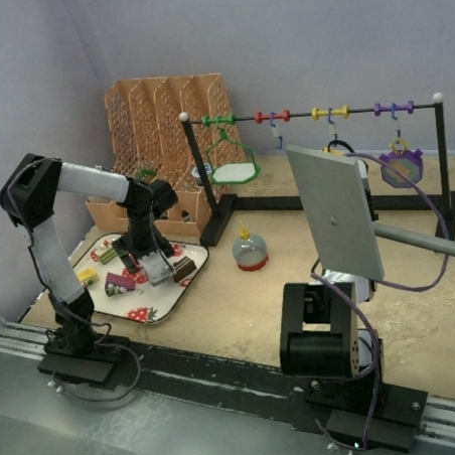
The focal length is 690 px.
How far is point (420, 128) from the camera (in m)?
1.69
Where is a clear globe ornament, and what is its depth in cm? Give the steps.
Location: (253, 251)
Edge pixels: (240, 232), (259, 269)
Apparent span = √((259 - 240)² + (269 - 232)²) = 42 px
True span ≈ 9.7 cm
Depth = focal length · true span / apparent span = 690 · 9.7 / 42 = 159.4 cm
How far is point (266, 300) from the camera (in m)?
1.49
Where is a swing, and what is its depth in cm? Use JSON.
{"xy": [248, 172], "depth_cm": 158.7}
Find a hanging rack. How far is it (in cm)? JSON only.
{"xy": [215, 230], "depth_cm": 168.7}
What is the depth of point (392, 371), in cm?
124.7
